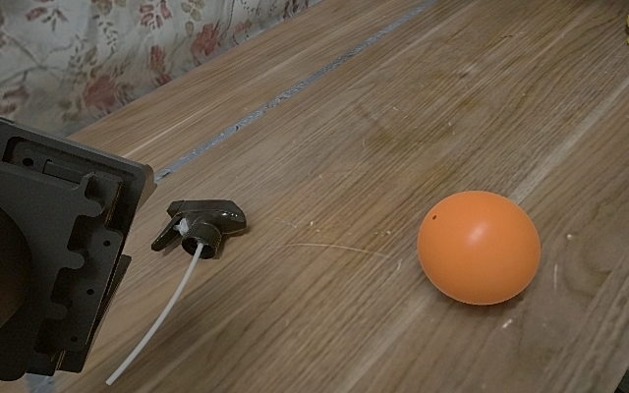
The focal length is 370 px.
How far is it from the black spray nozzle at <216, 222> over to the orange ball at <470, 242>?
1: 14.2 inches
2: 8.8 inches
-> 2
5.5 inches: is the black spray nozzle at <216, 222> farther than that from the camera?
1: Yes
2: No
-> 1
Quick sanity check: the spot at <135, 180> more than 3 inches out from the camera?
1: No
2: Yes
-> 2
What's the as-the-crow-flies distance from the spot at <546, 115> to the spot at <53, 388>?
1: 10.4 inches
2: 20.1 inches
3: 5.3 inches
4: 38.9 inches
-> 2
Depth estimate for the orange ball at <470, 242>, please.
1: 8.5 inches
2: 18.1 inches
-> 1
